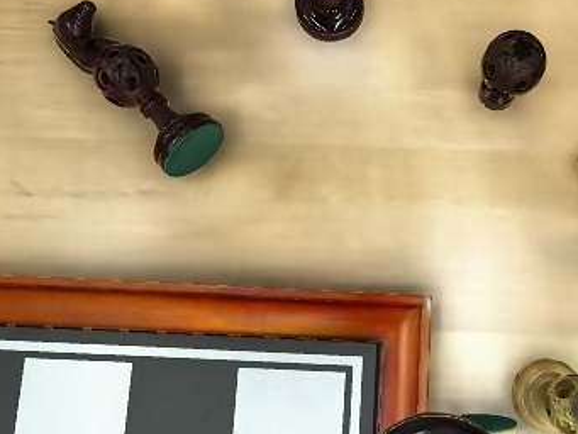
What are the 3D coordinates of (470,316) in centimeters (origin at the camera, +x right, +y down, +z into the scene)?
(7.5, 4.1, 25.1)

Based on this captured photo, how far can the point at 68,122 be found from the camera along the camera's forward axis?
0.951 ft

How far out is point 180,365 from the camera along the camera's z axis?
24.4cm

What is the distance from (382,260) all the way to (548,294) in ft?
0.232

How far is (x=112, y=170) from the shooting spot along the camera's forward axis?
0.283m

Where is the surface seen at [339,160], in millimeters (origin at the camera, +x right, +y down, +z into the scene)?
(23, -24, 270)

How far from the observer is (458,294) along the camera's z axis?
0.253 metres

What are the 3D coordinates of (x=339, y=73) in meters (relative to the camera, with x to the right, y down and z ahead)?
(0.023, -0.063, 0.278)

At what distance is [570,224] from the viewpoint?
252mm

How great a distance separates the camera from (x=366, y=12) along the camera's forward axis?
281 millimetres

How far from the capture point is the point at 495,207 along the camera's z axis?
25.7 centimetres

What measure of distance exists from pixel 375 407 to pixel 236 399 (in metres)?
0.052

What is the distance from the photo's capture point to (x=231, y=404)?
23.8 centimetres

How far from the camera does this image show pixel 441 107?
0.269 meters

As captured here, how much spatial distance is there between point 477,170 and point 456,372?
8.5 cm

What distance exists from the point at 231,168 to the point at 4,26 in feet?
0.398
